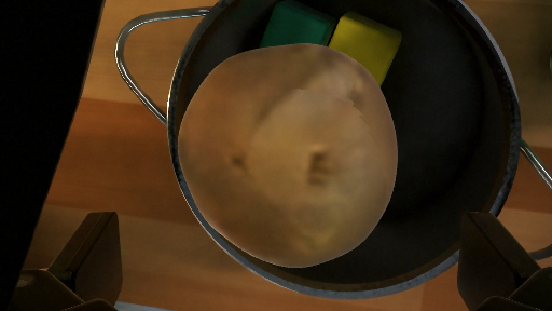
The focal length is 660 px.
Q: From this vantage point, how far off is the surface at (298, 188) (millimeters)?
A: 219
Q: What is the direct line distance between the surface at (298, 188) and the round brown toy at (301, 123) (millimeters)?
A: 22
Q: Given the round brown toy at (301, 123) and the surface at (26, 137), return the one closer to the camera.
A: surface at (26, 137)
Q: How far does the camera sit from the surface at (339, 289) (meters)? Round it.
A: 0.26
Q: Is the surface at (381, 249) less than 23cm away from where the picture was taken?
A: no
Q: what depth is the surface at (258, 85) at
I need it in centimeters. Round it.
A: 21
